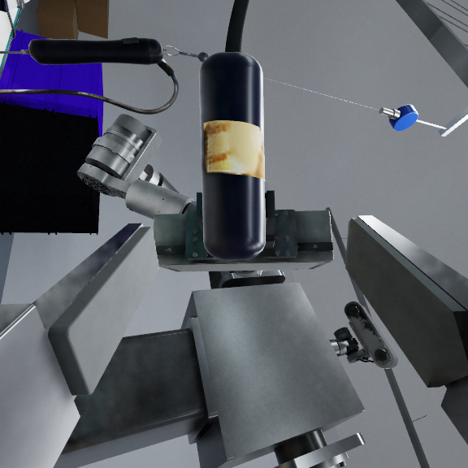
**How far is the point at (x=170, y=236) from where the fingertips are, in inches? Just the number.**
6.5

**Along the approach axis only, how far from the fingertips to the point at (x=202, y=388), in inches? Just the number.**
8.7

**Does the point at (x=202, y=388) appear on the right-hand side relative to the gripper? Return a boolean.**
false

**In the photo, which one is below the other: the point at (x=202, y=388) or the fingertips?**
the point at (x=202, y=388)

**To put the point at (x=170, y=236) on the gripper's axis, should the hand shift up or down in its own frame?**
down

